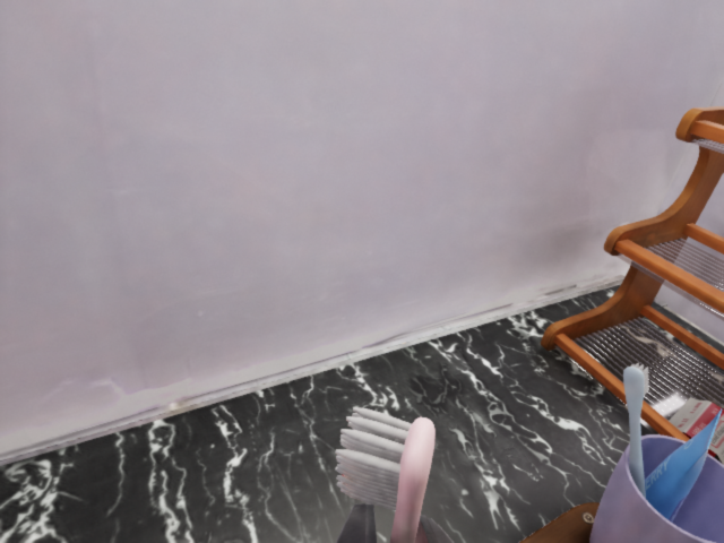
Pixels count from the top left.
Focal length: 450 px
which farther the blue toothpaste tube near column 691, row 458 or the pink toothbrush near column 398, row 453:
blue toothpaste tube
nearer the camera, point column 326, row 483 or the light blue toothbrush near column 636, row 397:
light blue toothbrush near column 636, row 397
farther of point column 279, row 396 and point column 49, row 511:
point column 279, row 396
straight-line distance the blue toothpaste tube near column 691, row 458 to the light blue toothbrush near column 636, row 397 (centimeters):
4.5
